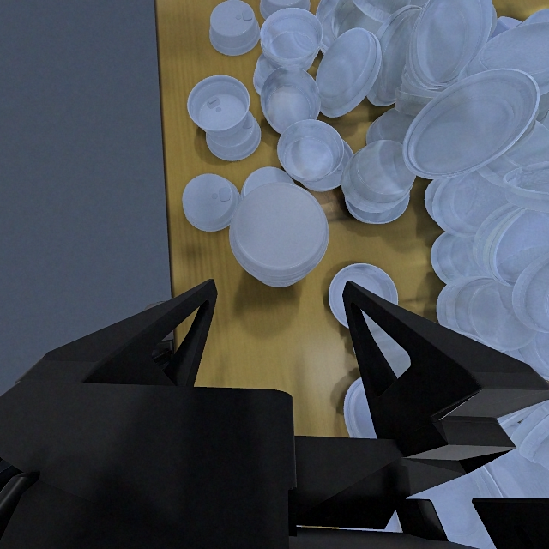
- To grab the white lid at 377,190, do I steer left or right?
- The answer is right.
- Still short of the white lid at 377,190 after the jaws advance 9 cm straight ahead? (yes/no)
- yes
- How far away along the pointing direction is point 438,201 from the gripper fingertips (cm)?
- Around 13.8 cm to go.
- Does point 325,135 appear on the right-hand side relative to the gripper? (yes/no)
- yes
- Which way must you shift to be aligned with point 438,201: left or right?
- Confirmed: right.
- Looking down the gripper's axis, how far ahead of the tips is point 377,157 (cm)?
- Point 377,157 is 15.7 cm ahead.
